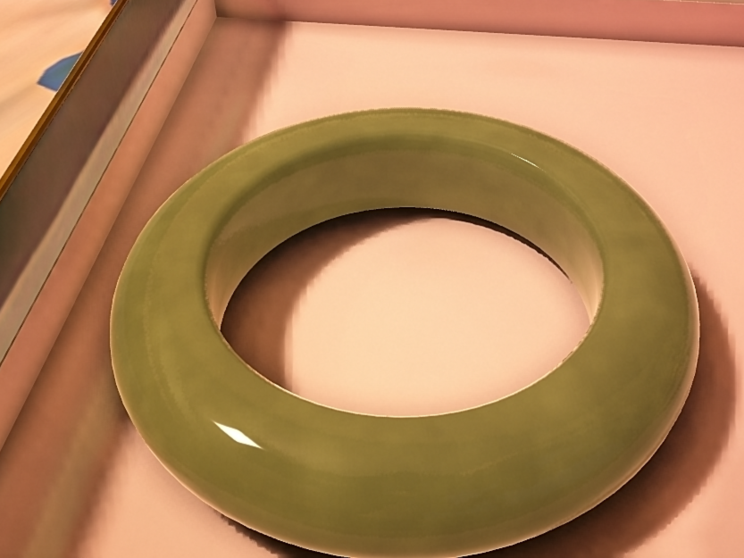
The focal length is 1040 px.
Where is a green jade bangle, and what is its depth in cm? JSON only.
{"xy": [206, 392], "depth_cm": 12.8}
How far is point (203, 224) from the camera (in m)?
0.151
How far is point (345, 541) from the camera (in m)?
0.120
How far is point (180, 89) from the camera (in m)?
0.209
